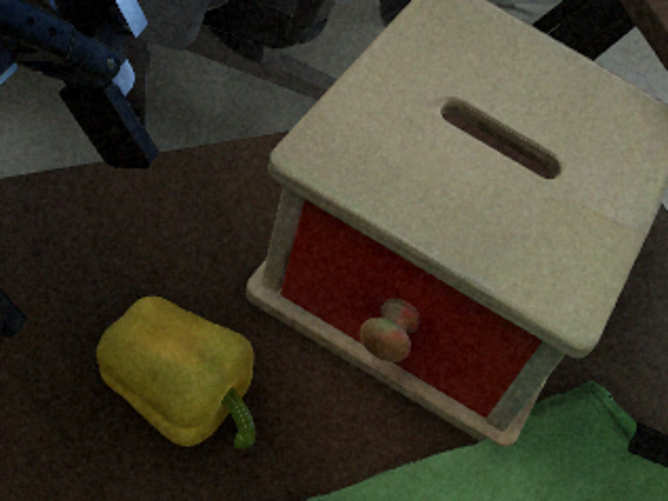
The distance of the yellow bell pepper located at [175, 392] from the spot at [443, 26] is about 0.200 m.
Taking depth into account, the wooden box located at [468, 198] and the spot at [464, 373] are 0.088 m apart.
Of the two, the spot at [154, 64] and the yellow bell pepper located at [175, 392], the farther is the spot at [154, 64].
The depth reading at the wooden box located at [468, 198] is 0.391 m.
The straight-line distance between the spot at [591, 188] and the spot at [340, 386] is 0.150 m.
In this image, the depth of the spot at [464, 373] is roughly 0.435 m.
